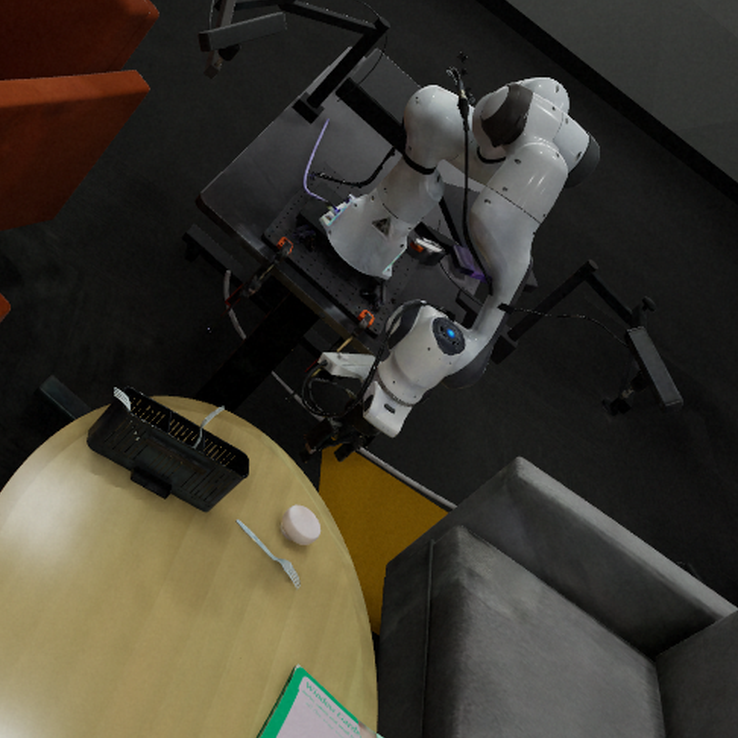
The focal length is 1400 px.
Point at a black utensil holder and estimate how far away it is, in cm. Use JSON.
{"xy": [152, 453], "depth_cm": 236.4}
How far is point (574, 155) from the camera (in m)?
2.347
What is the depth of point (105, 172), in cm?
407.8
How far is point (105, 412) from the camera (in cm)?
236.8
